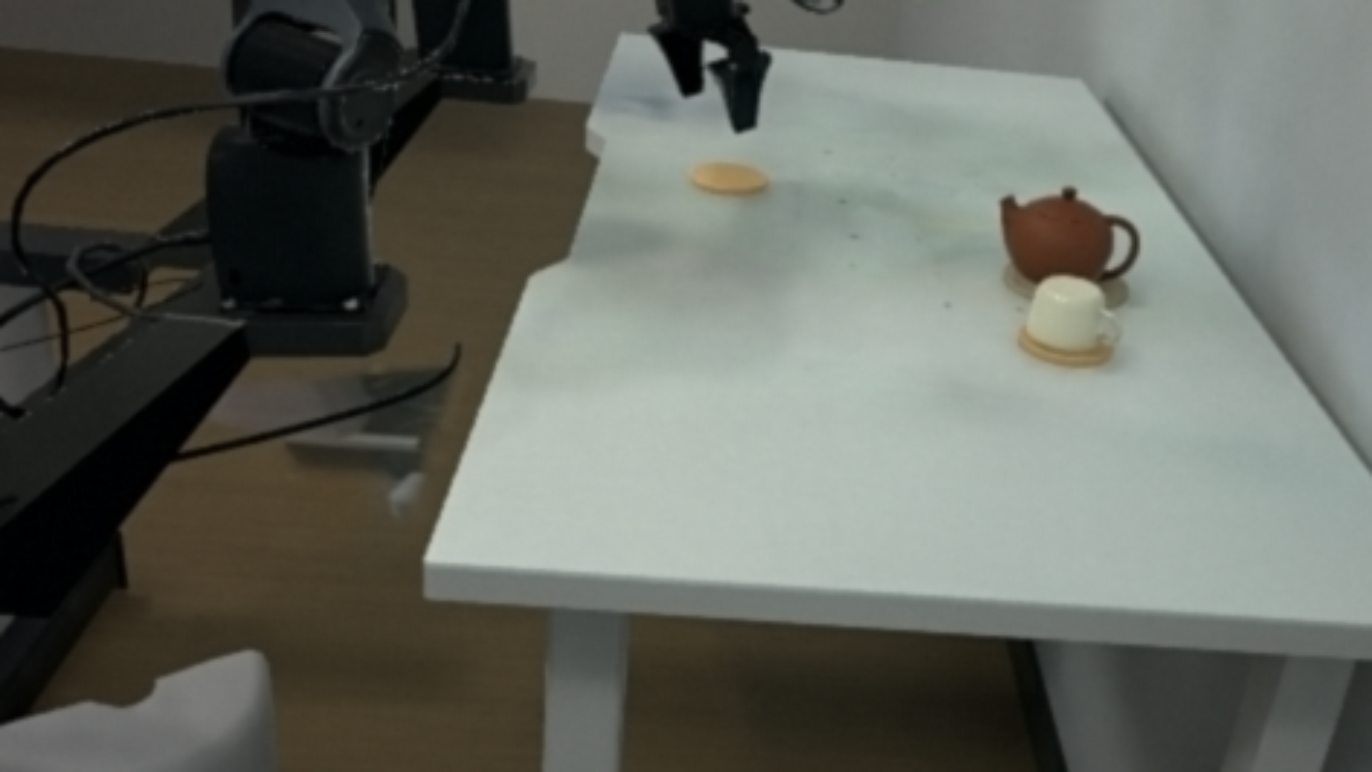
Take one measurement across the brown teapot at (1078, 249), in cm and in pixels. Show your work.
True size: about 11.0 cm
Endpoints: (1003, 235), (1135, 261)
Size in the image = sqrt((1135 - 1003)^2 + (261 - 235)^2) = 135 px
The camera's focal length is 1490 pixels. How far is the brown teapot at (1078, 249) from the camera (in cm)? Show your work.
Depth = focal length * true size / size in the image = 1490 * 11.0 / 135 = 121.4 cm
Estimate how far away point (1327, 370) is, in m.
1.097
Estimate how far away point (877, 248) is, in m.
1.276
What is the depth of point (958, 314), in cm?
116.4
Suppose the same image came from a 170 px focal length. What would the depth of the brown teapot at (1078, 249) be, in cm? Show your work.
Depth = focal length * true size / size in the image = 170 * 11.0 / 135 = 13.9 cm
